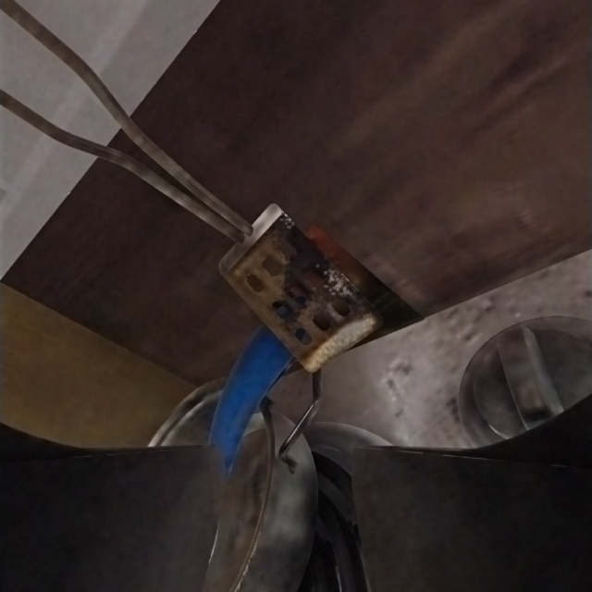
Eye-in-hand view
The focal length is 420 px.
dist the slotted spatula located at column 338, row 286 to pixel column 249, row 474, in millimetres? 111
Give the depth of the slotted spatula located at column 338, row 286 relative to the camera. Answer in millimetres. 103
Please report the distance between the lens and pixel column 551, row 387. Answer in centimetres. 11.6
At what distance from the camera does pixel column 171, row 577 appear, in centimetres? 6.3
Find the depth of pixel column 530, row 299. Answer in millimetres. 151
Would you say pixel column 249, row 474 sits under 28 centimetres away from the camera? Yes
